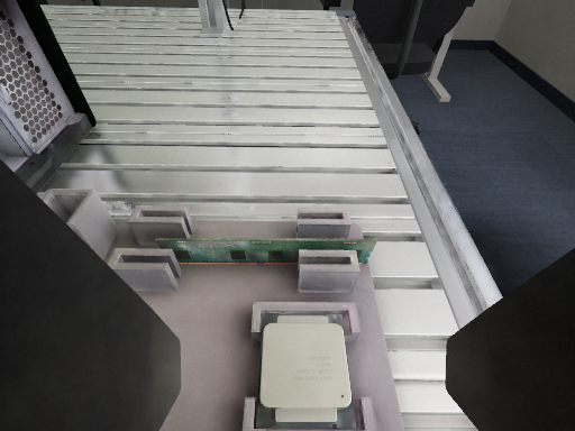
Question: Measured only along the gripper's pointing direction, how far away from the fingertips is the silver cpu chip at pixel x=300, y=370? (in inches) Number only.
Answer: 3.1

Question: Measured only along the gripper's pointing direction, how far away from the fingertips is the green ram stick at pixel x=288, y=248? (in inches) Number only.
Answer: 4.9

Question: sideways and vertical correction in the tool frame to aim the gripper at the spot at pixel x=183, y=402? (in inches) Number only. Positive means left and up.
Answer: (2.2, -2.6)

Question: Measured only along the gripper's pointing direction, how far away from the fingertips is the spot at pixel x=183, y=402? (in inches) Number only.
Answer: 3.2

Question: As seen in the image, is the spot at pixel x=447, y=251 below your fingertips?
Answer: no

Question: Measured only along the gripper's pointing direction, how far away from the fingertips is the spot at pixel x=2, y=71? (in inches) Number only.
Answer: 7.0

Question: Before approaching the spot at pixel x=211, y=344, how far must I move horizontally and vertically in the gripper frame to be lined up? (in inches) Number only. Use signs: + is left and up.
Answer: (1.9, -1.8)

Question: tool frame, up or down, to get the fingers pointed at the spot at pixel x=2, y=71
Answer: up

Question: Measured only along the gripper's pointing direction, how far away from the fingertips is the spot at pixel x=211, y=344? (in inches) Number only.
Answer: 4.0

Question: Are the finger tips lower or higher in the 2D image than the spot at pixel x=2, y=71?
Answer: lower

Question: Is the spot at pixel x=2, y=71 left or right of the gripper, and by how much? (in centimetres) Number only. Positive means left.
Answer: 22.7

